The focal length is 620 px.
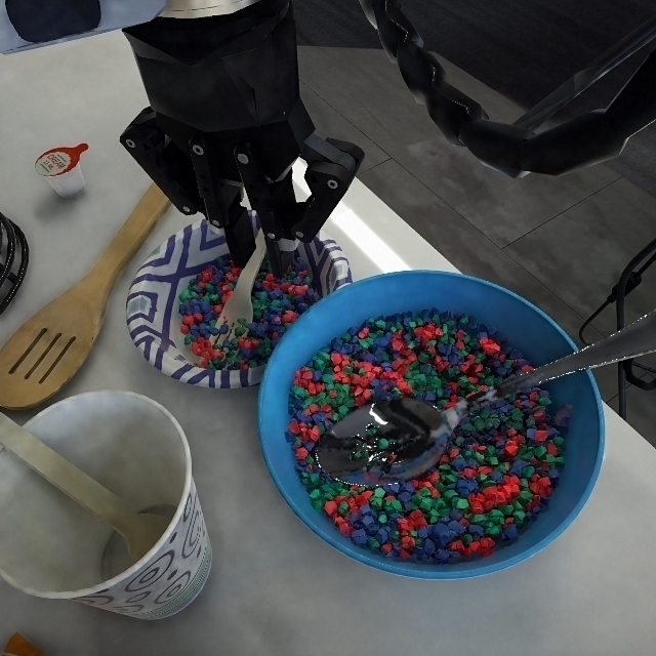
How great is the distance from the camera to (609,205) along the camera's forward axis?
5.522 ft

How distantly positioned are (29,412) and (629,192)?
1.708 metres

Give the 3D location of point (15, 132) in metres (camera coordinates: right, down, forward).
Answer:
(-0.297, -0.186, 0.592)

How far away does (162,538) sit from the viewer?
0.787ft

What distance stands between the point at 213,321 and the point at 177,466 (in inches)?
5.69

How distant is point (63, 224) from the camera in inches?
20.20

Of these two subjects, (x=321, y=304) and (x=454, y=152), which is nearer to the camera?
(x=321, y=304)

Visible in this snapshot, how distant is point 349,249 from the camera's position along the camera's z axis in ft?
1.565

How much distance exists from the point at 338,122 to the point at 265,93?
5.840 ft

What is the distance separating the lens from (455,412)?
1.109ft

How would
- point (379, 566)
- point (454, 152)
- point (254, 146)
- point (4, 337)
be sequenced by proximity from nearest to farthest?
point (379, 566) → point (254, 146) → point (4, 337) → point (454, 152)

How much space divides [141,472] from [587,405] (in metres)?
0.237

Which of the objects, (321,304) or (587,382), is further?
(321,304)

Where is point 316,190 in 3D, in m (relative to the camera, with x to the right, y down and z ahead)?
(-0.006, -0.070, 0.314)

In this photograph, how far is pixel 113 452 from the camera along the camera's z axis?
0.315 meters

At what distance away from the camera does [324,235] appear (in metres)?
0.437

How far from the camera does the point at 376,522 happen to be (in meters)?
0.311

